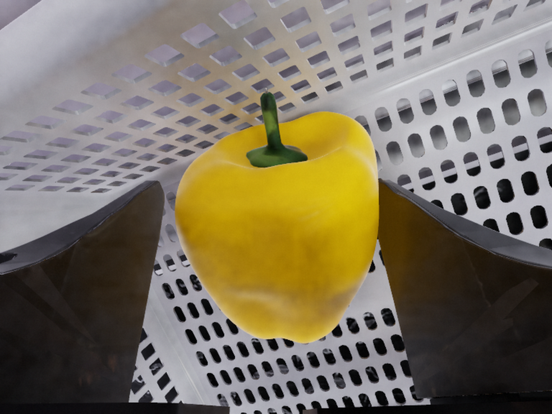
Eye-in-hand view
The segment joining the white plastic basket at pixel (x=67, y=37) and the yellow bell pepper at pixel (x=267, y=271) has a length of 7.7 cm.
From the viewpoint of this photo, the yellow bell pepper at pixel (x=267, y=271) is 11.1 cm away.
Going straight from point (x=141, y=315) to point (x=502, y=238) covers 11.4 cm.
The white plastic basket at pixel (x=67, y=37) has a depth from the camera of 7.4 cm.
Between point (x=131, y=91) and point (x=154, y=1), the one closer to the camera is point (x=154, y=1).
